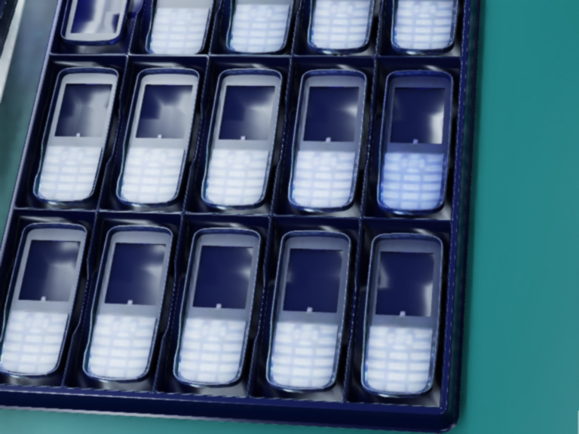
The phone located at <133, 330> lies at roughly ninety-six centimetres from the camera.
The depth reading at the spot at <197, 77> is one hundred six centimetres.
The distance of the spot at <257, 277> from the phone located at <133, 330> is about ten centimetres.
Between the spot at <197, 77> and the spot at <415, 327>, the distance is twenty-eight centimetres.
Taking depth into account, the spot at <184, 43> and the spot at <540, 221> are thirty-two centimetres apart.
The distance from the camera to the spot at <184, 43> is one hundred seven centimetres.
